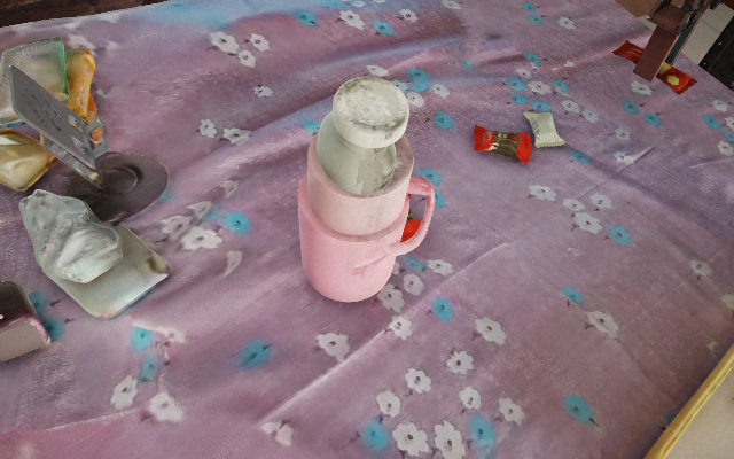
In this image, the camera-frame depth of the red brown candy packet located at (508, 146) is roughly 54.5 cm.
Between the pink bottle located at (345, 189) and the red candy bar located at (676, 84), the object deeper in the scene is the red candy bar.
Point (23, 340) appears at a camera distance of 37.0 cm.
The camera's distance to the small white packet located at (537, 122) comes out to 57.2 cm.
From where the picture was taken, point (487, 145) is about 54.7 cm away.
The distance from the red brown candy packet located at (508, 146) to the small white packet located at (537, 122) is 5.6 cm.
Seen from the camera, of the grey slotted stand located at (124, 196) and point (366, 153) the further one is the grey slotted stand located at (124, 196).
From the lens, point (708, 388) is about 38.4 cm away.
